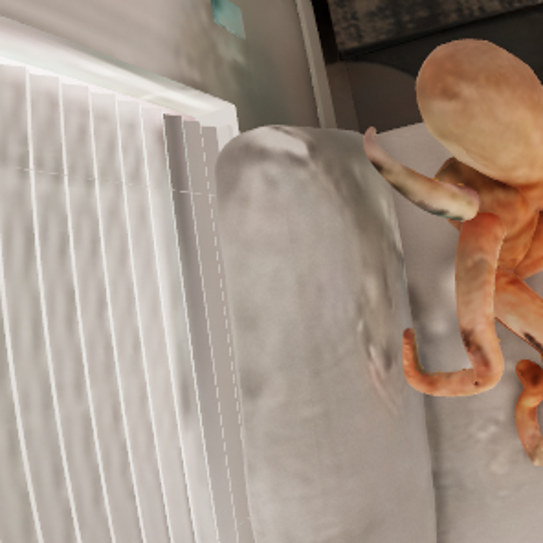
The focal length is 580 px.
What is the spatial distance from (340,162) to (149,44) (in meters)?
0.337

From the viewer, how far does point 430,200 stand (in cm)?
70.1

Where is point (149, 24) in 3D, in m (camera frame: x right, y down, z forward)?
(-0.182, -0.370, 0.808)

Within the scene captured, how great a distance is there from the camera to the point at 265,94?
1.153 metres

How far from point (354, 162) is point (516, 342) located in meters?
0.413

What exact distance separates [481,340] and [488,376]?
0.170 ft

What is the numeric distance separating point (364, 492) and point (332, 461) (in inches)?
3.06

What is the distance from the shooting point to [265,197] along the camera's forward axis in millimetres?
759

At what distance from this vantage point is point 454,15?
52.74 inches

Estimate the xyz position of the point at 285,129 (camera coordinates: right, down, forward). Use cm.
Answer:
(2.0, -19.8, 79.8)

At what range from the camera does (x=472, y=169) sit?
0.756m

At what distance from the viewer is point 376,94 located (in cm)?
145.1

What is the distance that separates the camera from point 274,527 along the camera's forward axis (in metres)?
0.726

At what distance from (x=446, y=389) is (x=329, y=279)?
0.223m

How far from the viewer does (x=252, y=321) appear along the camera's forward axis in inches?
29.65

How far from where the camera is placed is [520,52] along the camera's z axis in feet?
4.197

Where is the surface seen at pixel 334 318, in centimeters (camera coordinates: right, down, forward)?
(8.4, 6.3, 77.1)
